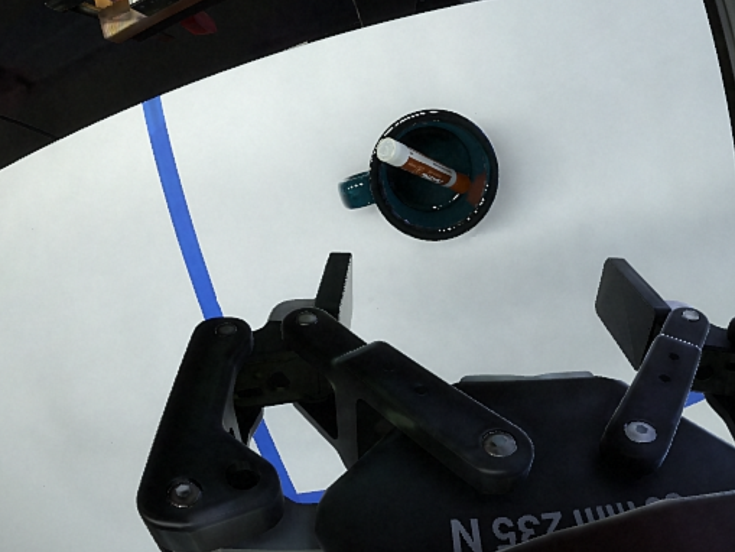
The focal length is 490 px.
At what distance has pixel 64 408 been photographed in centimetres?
57.3

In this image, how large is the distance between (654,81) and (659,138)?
2.38 inches

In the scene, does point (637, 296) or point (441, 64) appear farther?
point (441, 64)

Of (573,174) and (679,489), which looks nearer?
(679,489)

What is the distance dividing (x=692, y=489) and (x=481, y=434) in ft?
0.13

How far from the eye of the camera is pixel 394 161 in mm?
354

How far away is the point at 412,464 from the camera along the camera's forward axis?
7.8 cm

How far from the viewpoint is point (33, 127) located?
120.4cm

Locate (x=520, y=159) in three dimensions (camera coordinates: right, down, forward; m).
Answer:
(0.150, -0.113, 0.449)

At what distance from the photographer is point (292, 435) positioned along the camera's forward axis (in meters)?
0.55

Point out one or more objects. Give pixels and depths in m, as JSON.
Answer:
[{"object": "marker", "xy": [429, 172], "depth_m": 0.387}]

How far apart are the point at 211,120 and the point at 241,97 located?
0.04 meters

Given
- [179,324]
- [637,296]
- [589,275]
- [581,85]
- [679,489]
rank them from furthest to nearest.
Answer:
[179,324] > [589,275] > [581,85] > [637,296] > [679,489]

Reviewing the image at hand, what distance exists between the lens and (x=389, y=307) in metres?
0.50

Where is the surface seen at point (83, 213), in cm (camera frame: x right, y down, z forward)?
(-32.9, -6.5, 49.2)

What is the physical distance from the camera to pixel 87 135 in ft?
1.53

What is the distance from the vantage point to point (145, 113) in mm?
457

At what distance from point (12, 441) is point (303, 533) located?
2.648 feet
